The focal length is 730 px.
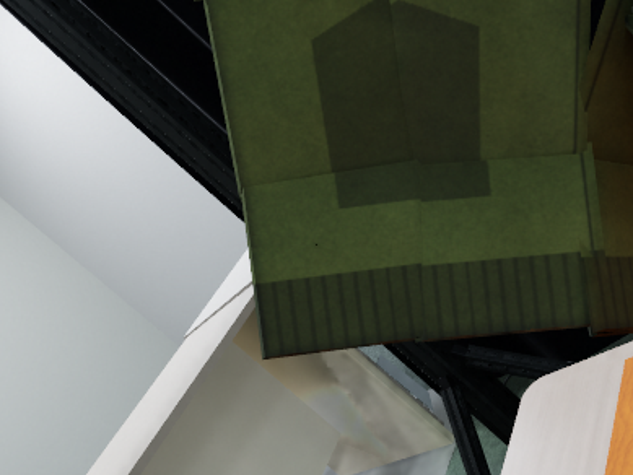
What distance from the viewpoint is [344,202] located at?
316mm

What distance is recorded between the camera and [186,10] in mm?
1844

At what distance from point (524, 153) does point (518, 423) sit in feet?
1.749

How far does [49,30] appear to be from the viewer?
162.3 cm

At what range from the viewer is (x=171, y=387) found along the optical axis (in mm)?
1988

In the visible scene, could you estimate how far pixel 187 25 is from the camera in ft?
6.145

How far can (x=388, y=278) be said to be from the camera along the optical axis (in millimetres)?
315

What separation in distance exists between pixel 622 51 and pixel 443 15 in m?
0.079

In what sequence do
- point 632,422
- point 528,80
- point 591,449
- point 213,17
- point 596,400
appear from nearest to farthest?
point 213,17, point 528,80, point 632,422, point 591,449, point 596,400

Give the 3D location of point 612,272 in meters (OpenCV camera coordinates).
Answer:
(0.128, 0.016, 0.330)

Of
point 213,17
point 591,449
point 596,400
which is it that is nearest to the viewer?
point 213,17

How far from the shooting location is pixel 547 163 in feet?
1.080

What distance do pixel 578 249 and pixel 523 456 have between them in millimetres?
477

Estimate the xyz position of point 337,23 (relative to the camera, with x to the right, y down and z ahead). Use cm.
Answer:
(0.8, -8.8, 30.9)

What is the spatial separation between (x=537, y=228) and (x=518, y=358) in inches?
59.48

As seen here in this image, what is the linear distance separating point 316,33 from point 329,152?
48mm

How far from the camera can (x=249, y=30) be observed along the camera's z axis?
30.4 centimetres

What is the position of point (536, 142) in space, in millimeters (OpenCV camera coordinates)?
(94, -40, 328)

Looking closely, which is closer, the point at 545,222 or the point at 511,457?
the point at 545,222

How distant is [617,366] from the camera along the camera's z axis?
73.4 centimetres

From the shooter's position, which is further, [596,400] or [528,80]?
[596,400]

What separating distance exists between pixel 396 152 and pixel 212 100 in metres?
1.721

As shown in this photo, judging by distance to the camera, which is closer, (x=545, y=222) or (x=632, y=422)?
(x=545, y=222)
